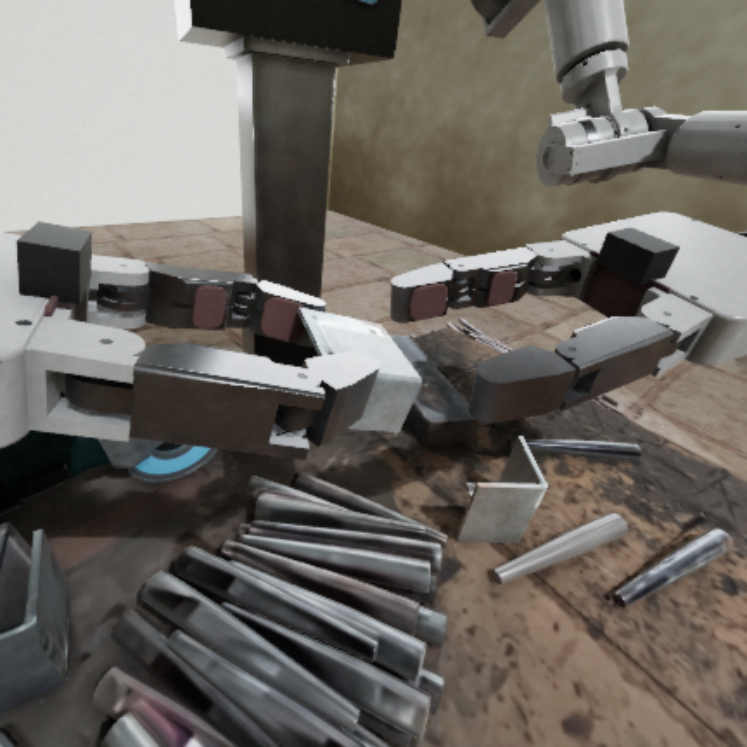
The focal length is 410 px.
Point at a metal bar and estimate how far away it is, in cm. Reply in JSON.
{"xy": [313, 536], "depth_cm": 33.3}
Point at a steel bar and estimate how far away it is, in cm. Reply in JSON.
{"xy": [606, 450], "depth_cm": 48.1}
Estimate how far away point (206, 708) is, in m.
0.238
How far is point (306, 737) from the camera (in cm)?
22.3
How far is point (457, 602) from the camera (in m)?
0.328
